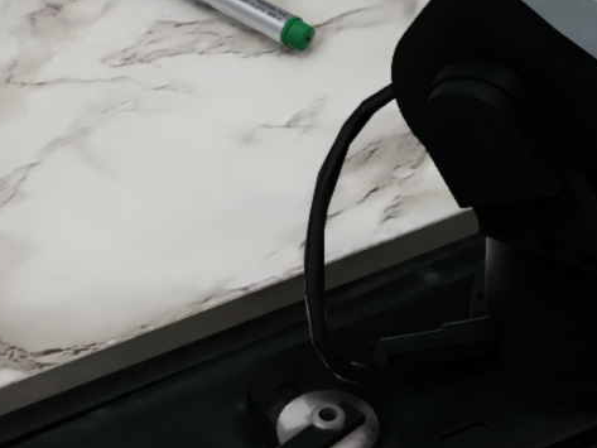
viewer distance to the spot at 389,425	38.8 inches
Distance (the spot at 189,389, the spot at 90,332)	1.5 inches
measured depth of the spot at 91,193	42.5 inches
the spot at 200,62 → the spot at 389,425 length	7.4 inches
measured depth of the spot at 330,249	41.8 inches
the spot at 200,62 distance to camera	44.2 inches
